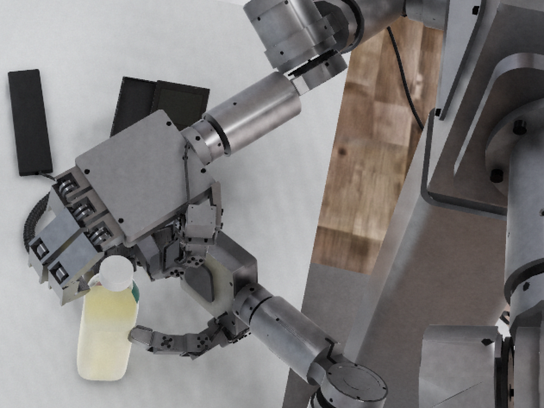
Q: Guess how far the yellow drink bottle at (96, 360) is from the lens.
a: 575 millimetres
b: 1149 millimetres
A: b
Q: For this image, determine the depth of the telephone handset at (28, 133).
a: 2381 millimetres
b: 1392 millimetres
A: b
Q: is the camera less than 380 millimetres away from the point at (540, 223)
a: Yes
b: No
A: b
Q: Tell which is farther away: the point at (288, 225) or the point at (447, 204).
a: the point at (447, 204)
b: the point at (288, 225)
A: b
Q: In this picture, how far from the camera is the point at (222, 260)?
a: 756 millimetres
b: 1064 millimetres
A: b
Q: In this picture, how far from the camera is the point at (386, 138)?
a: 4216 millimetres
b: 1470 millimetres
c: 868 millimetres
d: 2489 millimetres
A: d
